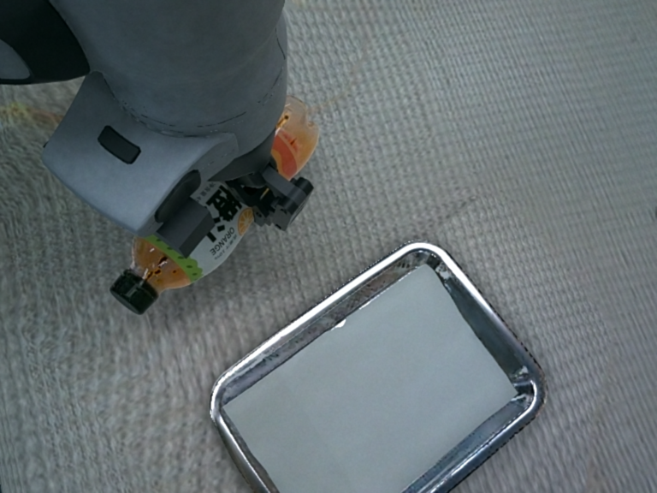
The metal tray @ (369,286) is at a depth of 54 centimeters.
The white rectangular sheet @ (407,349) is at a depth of 53 centimeters.
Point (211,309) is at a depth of 53 centimeters.
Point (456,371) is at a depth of 53 centimeters.
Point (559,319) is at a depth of 56 centimeters.
